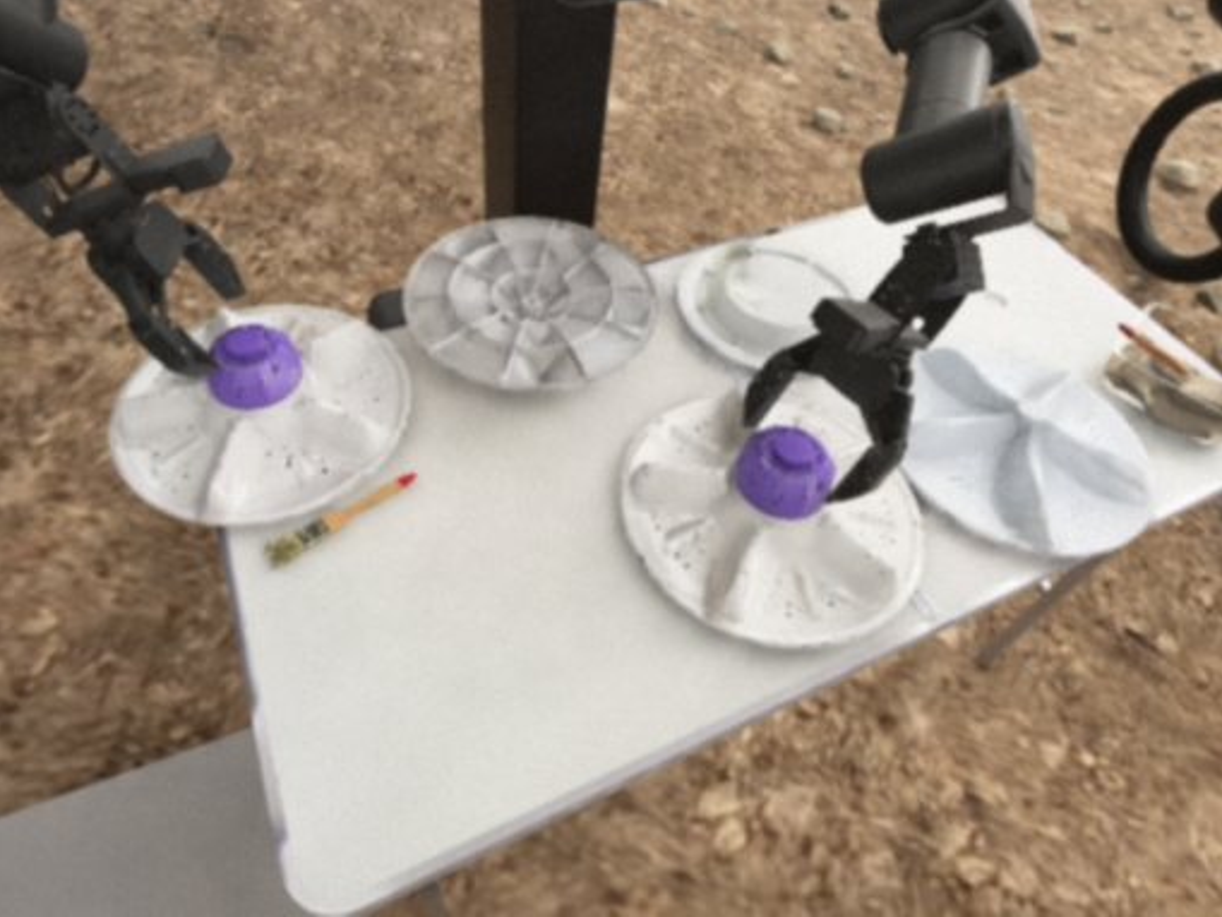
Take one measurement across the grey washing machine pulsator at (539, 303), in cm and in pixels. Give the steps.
True size: about 30.7 cm
Edges: (403, 303), (657, 303)
Apparent size = 657 - 403 = 254 px
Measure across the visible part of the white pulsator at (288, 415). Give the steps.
True size: about 31.6 cm
Edges: (110, 415), (407, 415)
Apparent size = 407 - 110 = 297 px
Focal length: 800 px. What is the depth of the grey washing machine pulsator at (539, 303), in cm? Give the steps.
Depth = focal length * true size / apparent size = 800 * 30.7 / 254 = 96.7 cm
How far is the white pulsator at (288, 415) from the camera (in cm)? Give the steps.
Depth = focal length * true size / apparent size = 800 * 31.6 / 297 = 85.1 cm
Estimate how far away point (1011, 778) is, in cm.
136.1
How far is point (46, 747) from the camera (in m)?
1.297
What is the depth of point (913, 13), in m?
0.817
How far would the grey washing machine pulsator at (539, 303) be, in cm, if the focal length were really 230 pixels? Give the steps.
Depth = focal length * true size / apparent size = 230 * 30.7 / 254 = 27.8 cm
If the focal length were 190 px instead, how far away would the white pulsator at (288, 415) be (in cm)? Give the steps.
Depth = focal length * true size / apparent size = 190 * 31.6 / 297 = 20.2 cm
